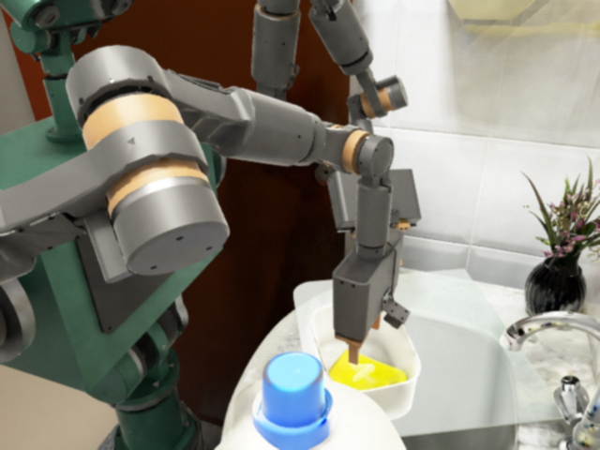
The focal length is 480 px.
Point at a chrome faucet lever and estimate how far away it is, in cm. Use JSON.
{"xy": [567, 401], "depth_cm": 65.1}
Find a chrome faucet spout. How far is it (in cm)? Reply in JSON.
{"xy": [541, 322], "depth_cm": 56.9}
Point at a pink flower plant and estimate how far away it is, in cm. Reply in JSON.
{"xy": [561, 282], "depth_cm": 79.9}
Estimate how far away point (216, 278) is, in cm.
131.0
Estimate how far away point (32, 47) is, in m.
0.49
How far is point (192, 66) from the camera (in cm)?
102.5
